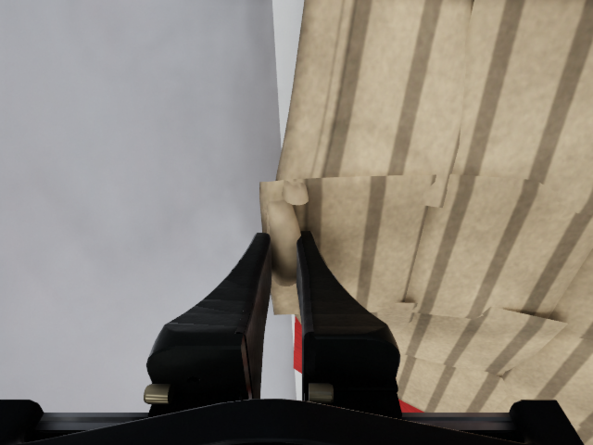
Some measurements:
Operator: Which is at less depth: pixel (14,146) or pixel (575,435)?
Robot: Pixel (575,435)
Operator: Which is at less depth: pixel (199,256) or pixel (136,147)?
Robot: Pixel (136,147)
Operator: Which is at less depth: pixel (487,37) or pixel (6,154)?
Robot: Pixel (487,37)
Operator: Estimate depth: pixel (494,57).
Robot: Approximately 13.5 centimeters
